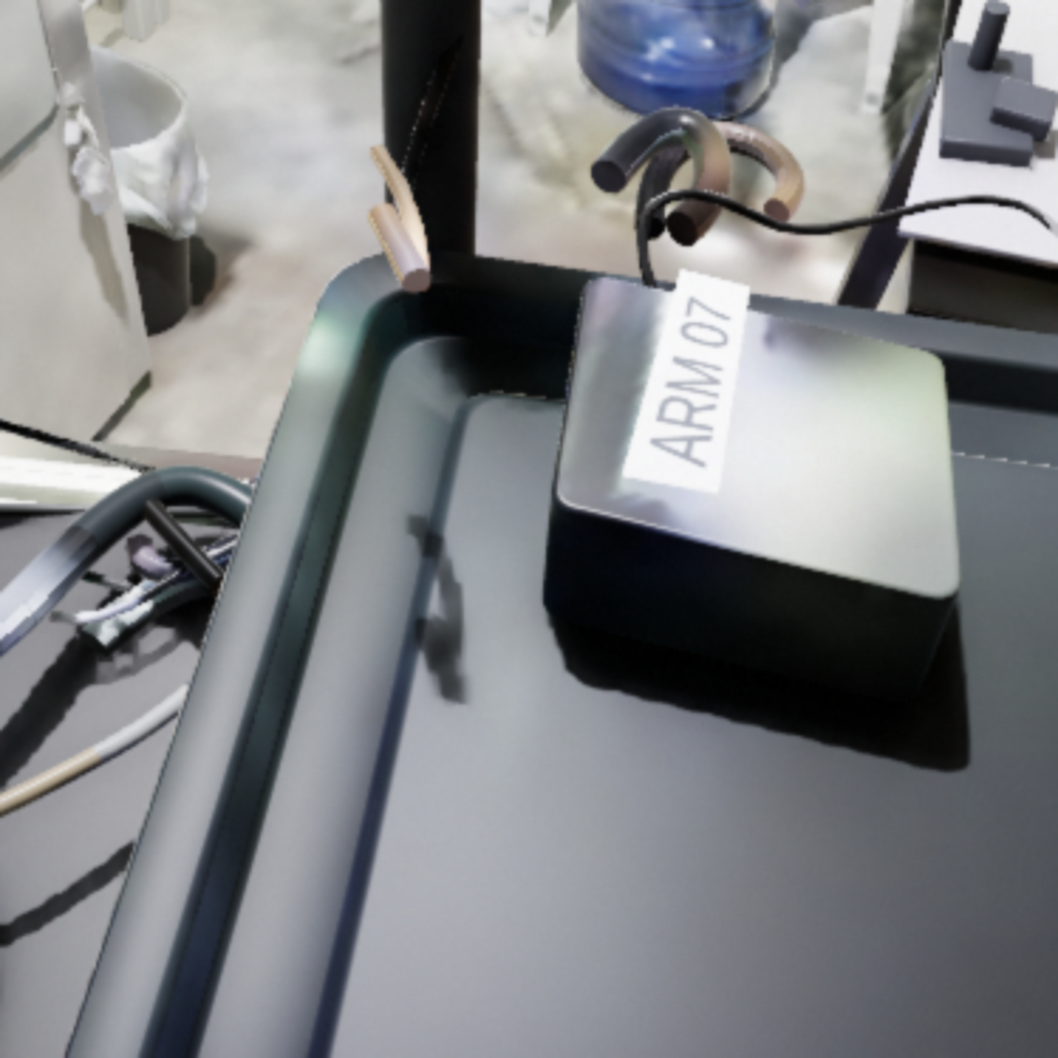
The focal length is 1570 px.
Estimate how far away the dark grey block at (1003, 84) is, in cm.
104.1
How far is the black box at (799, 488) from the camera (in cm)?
45.1
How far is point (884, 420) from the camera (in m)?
0.474
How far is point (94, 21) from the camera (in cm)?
218.7
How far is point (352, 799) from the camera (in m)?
0.435
